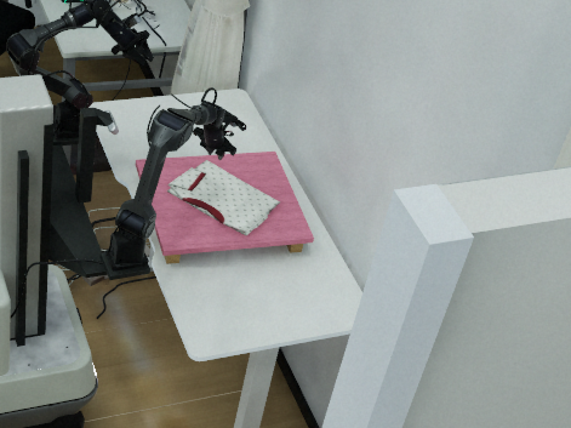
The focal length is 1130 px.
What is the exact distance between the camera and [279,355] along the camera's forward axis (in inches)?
163.90

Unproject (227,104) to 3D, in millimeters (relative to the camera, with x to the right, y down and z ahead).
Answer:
(-210, -393, 4073)

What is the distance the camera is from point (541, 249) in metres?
1.605

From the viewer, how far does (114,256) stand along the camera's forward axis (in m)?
3.100

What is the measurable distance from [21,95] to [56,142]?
0.515 meters

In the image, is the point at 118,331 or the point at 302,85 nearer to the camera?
the point at 302,85

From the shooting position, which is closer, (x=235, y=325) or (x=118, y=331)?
(x=235, y=325)

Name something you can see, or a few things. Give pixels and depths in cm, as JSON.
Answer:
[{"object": "board", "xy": [209, 234], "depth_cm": 343.2}]

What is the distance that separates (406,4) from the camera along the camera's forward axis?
9.955 feet

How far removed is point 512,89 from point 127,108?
67.24 inches

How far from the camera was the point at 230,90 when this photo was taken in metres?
4.143

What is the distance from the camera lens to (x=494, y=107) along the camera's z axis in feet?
8.915

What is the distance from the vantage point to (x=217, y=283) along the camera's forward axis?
3.394 m

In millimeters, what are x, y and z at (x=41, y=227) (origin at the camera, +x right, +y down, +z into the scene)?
(-706, 39, 3262)

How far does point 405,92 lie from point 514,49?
534 millimetres

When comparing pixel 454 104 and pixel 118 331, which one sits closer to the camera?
pixel 454 104

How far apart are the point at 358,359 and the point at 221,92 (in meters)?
2.502

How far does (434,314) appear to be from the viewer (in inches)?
62.94
